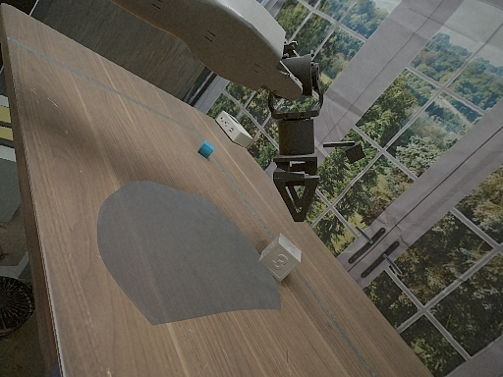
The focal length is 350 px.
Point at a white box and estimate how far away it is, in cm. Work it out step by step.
Location: (236, 130)
Edges: (219, 113), (247, 145)
Apparent size = sqrt((247 - 219)^2 + (145 - 113)^2) = 43 px
Actual size: about 15.7 cm
Distance from the camera = focal length * actual size / apparent size = 350 * 15.7 / 43 = 127.8 cm
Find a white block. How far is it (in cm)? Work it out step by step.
Location: (291, 251)
Edges: (268, 245), (293, 269)
Apparent size = sqrt((293 - 268)^2 + (269 - 245)^2) = 35 px
Actual size: about 6.3 cm
Distance from the camera = focal length * actual size / apparent size = 350 * 6.3 / 35 = 63.0 cm
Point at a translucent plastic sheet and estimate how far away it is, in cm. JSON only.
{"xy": [170, 279], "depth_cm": 40.9}
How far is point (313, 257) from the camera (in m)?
0.811
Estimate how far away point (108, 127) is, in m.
0.622
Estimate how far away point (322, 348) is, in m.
0.522
